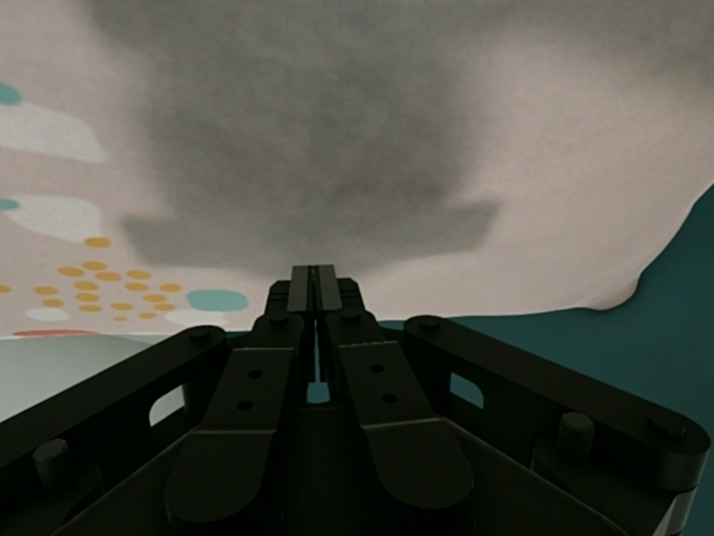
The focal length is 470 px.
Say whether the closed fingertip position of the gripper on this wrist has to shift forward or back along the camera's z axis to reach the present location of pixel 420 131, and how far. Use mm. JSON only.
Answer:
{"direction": "back", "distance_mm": 18}

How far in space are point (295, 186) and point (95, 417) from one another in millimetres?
86

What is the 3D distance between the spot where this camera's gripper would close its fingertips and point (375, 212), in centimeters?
3.6

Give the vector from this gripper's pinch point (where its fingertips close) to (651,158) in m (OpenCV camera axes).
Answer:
(0.107, -0.045, 0.002)

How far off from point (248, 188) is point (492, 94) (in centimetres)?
7.4

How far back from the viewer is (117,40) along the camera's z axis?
103 mm

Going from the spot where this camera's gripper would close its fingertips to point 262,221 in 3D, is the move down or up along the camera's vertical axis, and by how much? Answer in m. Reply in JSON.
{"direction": "up", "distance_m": 0.026}

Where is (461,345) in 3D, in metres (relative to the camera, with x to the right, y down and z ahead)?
(0.022, 0.017, 0.104)

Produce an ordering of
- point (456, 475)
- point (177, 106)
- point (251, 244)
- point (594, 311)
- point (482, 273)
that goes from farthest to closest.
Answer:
point (594, 311)
point (482, 273)
point (251, 244)
point (177, 106)
point (456, 475)

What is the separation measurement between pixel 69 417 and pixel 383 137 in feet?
0.334

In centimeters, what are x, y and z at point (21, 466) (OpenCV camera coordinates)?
(-5.3, 3.1, 7.2)

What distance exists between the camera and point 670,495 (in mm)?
76

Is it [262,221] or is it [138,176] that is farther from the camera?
[262,221]

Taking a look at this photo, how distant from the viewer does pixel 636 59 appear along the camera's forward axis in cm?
12.7

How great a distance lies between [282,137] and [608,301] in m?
0.317

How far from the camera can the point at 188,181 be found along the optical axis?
0.139 meters

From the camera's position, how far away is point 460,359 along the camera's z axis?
10.0cm

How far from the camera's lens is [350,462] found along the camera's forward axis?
73mm

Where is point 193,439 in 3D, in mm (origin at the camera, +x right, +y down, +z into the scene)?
(-23, 24, 65)

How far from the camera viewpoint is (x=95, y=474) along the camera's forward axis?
7.8 cm

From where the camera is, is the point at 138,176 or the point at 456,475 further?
the point at 138,176

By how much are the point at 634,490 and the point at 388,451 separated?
0.043 m

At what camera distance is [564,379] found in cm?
9.2

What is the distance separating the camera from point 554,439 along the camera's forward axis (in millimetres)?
88

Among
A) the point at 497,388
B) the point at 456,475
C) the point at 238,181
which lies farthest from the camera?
the point at 238,181

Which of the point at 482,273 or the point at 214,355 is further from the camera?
the point at 482,273

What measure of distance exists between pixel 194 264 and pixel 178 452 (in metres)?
0.112
